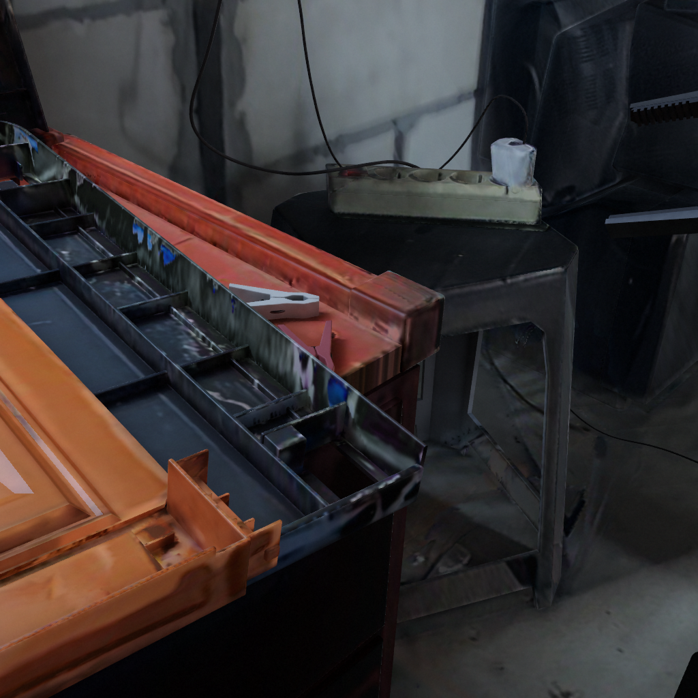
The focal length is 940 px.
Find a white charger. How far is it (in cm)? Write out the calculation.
Position in the image: (520, 161)
Edges: (513, 137), (513, 193)
Apparent size = 193 - 137 = 56 px
Real size ≈ 6.3 cm
Depth = focal length × real size / apparent size = 940 × 6.3 / 56 = 105.8 cm
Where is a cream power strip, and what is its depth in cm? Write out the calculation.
Position in the image: (403, 191)
Edges: (326, 187), (541, 199)
Apparent size = √((541 - 326)² + (199 - 187)²) = 215 px
Real size ≈ 23.5 cm
Depth = focal length × real size / apparent size = 940 × 23.5 / 215 = 102.7 cm
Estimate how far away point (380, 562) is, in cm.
58.5
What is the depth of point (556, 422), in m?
1.051
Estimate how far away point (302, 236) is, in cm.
101.7
